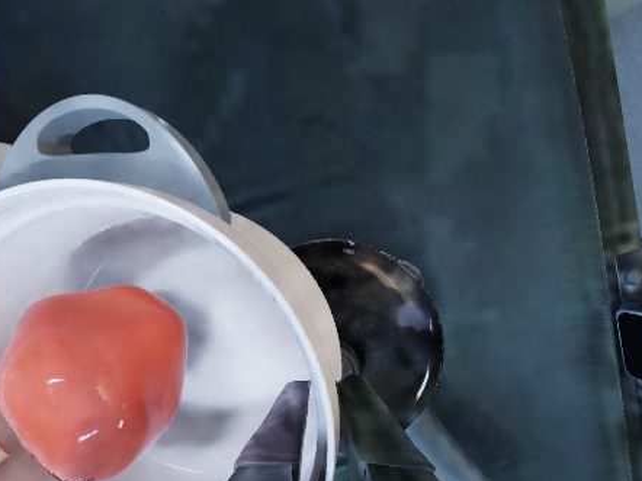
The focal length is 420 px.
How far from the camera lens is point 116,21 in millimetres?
232

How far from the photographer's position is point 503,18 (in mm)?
230

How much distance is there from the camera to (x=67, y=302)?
0.111 m

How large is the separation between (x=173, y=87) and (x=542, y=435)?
0.959 feet

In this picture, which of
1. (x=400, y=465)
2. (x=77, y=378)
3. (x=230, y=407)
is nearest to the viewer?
(x=400, y=465)

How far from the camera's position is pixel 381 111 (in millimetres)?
233

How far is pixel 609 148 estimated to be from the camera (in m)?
0.234

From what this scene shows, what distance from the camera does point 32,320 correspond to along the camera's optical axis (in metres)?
0.107

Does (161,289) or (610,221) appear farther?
(610,221)

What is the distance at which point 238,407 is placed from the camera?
0.471 feet

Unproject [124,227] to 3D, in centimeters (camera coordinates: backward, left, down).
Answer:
(-14.2, 6.8, -0.3)

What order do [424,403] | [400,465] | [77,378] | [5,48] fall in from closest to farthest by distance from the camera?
[400,465] < [77,378] < [424,403] < [5,48]

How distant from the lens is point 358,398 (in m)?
0.093

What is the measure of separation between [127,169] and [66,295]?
4.7 centimetres

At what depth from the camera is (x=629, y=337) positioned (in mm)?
223

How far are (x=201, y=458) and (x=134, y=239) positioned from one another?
0.086m

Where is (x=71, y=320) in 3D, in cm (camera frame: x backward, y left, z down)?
(-10.6, 6.6, 2.2)

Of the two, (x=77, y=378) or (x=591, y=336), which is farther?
(x=591, y=336)

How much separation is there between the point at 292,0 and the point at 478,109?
4.33 inches

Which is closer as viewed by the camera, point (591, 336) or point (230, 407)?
point (230, 407)

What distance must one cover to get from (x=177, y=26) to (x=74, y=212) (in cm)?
16.1

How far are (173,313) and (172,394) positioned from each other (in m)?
0.025

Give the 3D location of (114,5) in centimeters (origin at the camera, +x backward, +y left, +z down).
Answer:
(-23.1, 10.8, -11.8)
